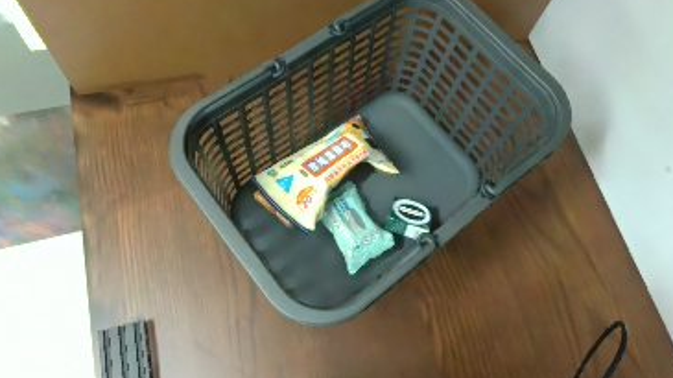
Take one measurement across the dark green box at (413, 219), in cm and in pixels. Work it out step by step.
True span: about 6.4 cm
Edge pixels: (389, 211), (431, 225)
Span in pixels = sqrt((431 - 389)^2 + (225 - 211)^2) = 44 px
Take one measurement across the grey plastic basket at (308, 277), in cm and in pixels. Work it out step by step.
True span: about 29.9 cm
Edge pixels: (301, 42), (449, 240)
Span in pixels = sqrt((449 - 301)^2 + (240 - 42)^2) = 247 px
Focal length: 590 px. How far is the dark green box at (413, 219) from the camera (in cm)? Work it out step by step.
Depth = focal length * true span / span in pixels = 590 * 6.4 / 44 = 85.8 cm
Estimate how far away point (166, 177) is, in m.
0.931
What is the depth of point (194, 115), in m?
0.675
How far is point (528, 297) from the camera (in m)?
0.892
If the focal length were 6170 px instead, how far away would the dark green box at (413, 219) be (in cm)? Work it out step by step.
Depth = focal length * true span / span in pixels = 6170 * 6.4 / 44 = 897.5 cm
